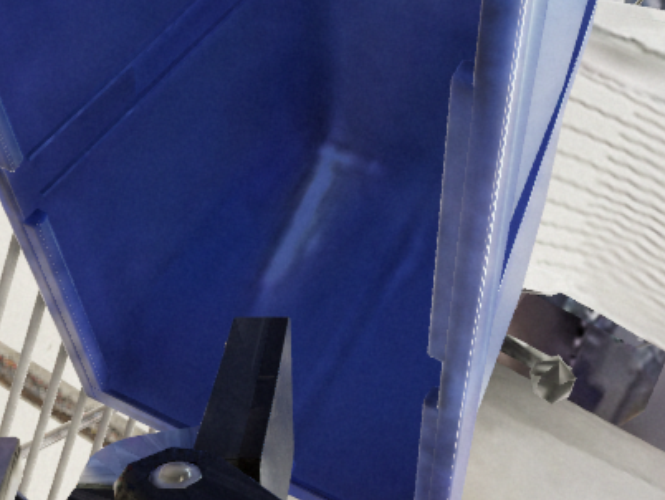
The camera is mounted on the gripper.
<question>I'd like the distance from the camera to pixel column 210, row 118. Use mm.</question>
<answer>About 387 mm.</answer>
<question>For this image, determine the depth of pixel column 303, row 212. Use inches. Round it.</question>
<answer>17 in or so.</answer>
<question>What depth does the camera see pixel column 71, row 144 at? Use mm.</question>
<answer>Its depth is about 326 mm.</answer>
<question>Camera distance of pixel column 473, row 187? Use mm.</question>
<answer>I'd say 211 mm.</answer>
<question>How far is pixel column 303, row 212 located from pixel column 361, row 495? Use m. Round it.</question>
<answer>I get 0.11 m.</answer>
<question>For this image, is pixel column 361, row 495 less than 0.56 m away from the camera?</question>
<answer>Yep.</answer>
